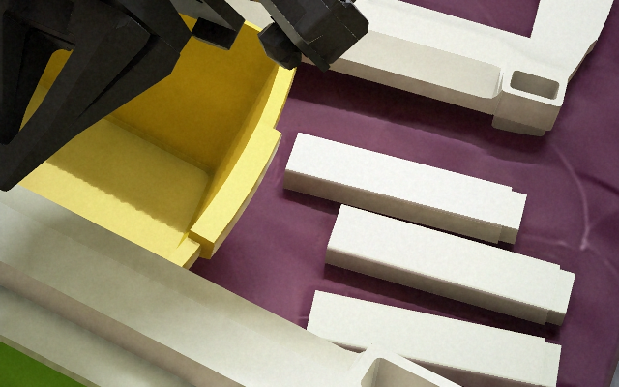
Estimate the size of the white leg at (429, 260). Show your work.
Real size ≈ 16.1 cm
Endpoints: (331, 233), (568, 299)
Apparent size = √((568 - 331)² + (299 - 233)²) = 246 px
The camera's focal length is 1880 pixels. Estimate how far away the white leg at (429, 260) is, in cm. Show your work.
Distance from the camera = focal length × real size / apparent size = 1880 × 16.1 / 246 = 123.0 cm
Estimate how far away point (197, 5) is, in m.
0.705
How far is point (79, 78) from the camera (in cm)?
66.3
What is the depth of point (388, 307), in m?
1.207
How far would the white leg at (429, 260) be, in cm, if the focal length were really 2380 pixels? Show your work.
Distance from the camera = focal length × real size / apparent size = 2380 × 16.1 / 246 = 155.8 cm
